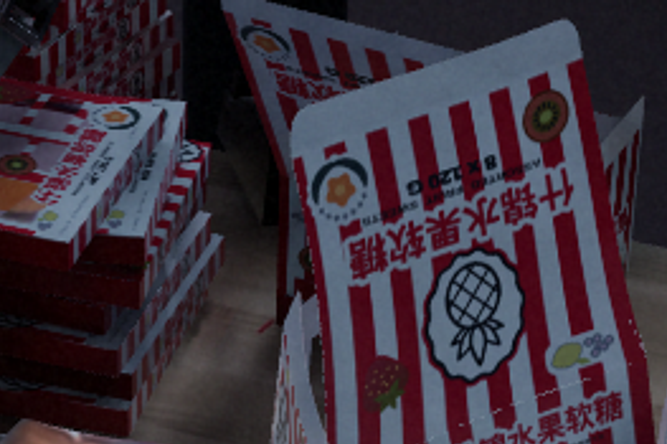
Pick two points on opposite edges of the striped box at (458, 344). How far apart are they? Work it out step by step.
Physical size ≈ 23.4 cm
Edge pixels: (276, 383), (631, 308)
Apparent size = sqrt((631 - 276)^2 + (383 - 308)^2) = 363 px
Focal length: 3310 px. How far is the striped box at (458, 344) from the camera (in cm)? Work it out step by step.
Distance = focal length * physical size / apparent size = 3310 * 23.4 / 363 = 213.4 cm
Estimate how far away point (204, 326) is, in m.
2.517
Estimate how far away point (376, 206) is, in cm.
195.0
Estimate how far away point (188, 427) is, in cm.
240.8
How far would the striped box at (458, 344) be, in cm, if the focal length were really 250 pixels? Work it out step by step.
Distance = focal length * physical size / apparent size = 250 * 23.4 / 363 = 16.1 cm
